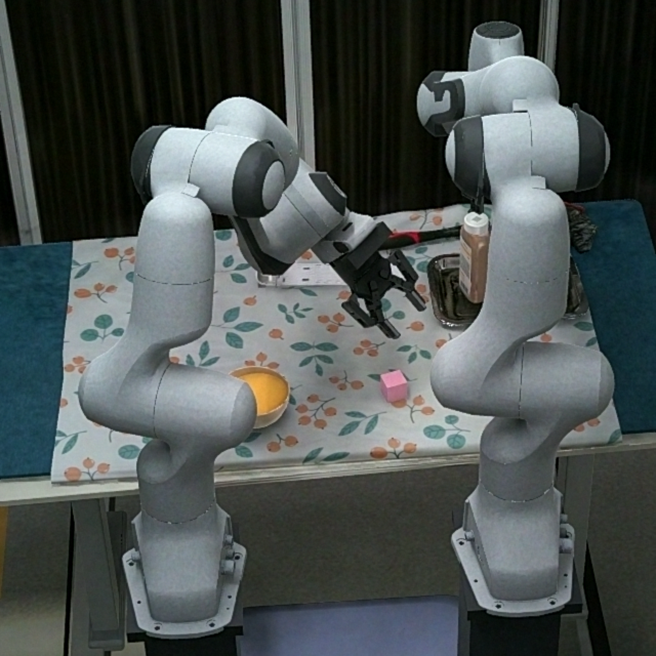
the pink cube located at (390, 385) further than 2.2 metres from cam yes
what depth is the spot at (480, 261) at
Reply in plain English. Close to 3.32 metres.
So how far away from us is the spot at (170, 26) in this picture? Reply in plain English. The camera is 3.39 metres from the spot at (170, 26).
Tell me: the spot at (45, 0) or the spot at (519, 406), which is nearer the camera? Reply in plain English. Closer: the spot at (519, 406)
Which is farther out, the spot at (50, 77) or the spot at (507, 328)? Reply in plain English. Looks like the spot at (50, 77).
